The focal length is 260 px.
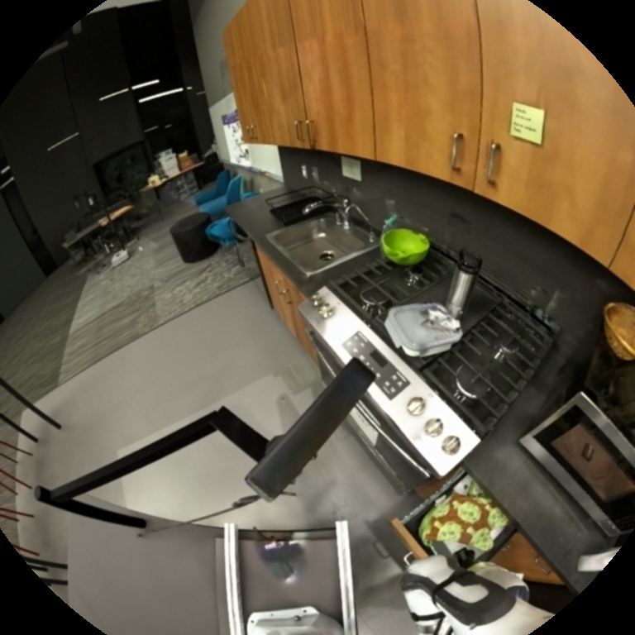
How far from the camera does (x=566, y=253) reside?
0.561 m

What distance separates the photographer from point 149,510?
3.749 ft

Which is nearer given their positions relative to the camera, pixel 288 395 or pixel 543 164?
pixel 543 164

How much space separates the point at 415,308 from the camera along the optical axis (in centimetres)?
77.2

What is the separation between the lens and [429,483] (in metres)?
0.906

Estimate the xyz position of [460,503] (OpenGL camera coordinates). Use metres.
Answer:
(0.402, -0.523, -0.533)

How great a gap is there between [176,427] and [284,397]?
843mm

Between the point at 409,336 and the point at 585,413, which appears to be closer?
the point at 585,413

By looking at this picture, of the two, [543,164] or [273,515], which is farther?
[273,515]

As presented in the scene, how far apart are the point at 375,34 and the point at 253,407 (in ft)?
6.589

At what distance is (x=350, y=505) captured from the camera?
1.171 m

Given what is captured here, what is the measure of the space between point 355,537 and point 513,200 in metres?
1.575

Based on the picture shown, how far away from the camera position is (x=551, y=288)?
669 mm

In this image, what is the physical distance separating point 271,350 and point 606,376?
196.6cm

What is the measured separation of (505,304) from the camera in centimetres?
79.7

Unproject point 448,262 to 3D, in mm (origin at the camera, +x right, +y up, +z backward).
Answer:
(550, 231, -993)

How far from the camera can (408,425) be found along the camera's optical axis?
2.046ft
